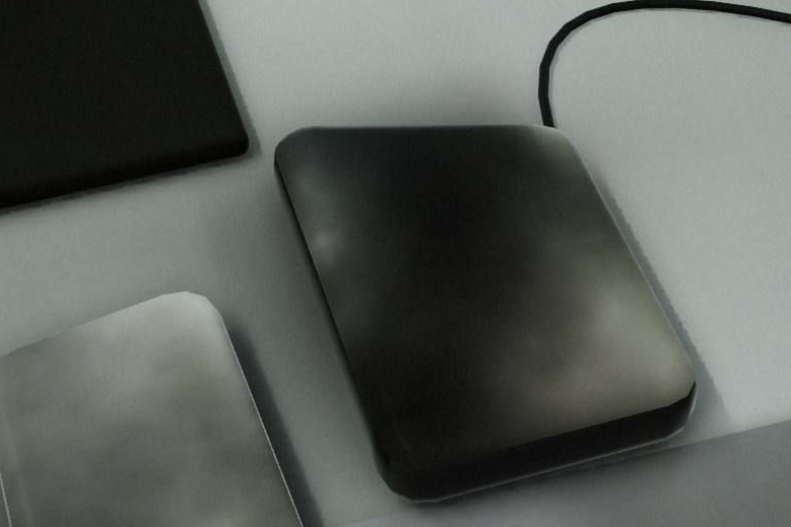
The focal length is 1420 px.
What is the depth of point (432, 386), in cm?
35.9
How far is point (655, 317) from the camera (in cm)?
37.7
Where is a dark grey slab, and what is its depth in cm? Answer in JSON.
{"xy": [488, 312], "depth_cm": 37.7}
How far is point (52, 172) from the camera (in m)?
0.436
